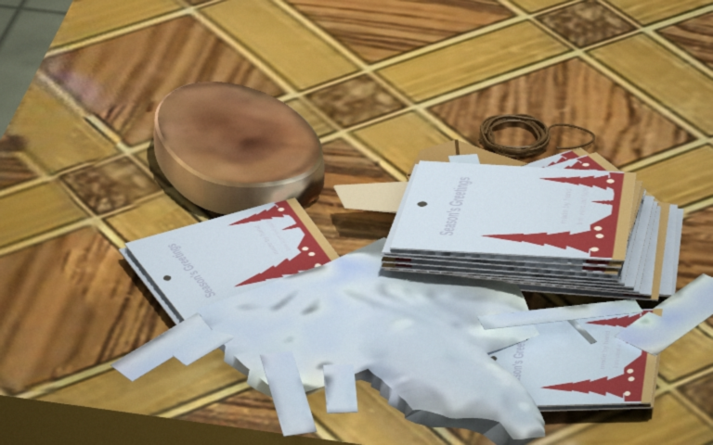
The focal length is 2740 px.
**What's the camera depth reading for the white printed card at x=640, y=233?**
~1.14 m.

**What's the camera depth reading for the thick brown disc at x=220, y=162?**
~1.18 m.

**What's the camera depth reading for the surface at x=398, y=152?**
~1.22 m.

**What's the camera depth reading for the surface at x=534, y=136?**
~1.23 m.

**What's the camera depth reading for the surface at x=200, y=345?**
~1.09 m.

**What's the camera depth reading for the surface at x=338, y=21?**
~1.31 m.

